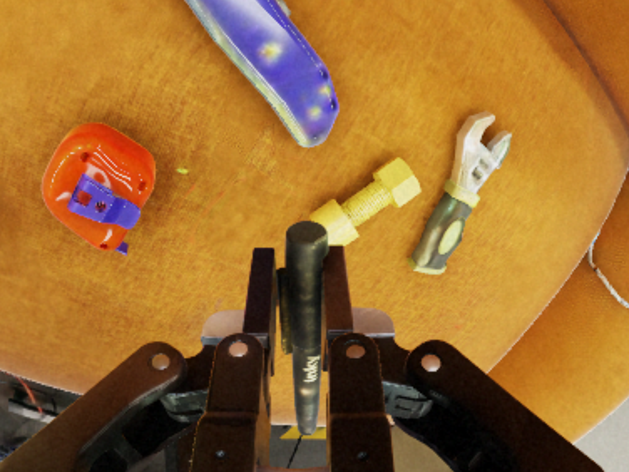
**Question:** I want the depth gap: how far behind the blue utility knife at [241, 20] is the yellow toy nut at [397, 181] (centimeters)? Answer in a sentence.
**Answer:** The depth of the yellow toy nut at [397, 181] exceeds that of the blue utility knife at [241, 20] by 7.2 cm.

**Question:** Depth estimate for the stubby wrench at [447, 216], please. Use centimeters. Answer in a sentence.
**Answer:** The distance from the camera to the stubby wrench at [447, 216] is 26.9 cm.

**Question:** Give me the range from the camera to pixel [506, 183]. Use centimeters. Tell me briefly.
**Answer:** Pixel [506, 183] has a depth from the camera of 29.6 cm.

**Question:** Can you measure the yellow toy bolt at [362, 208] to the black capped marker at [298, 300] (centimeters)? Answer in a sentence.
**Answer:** Measured in 3D, the distance from the yellow toy bolt at [362, 208] to the black capped marker at [298, 300] is 11.5 cm.

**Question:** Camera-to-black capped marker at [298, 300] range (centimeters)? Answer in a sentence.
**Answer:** The camera sees the black capped marker at [298, 300] at a depth of 13.3 cm.

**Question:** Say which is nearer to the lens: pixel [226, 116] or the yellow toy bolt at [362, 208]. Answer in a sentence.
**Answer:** Between pixel [226, 116] and the yellow toy bolt at [362, 208], the one that comes first in depth is pixel [226, 116].

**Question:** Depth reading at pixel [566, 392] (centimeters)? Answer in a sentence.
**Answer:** As far as I can tell, pixel [566, 392] is 45.0 cm from the camera.

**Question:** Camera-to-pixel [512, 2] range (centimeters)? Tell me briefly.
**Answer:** The range from the camera to pixel [512, 2] is 21.6 cm.

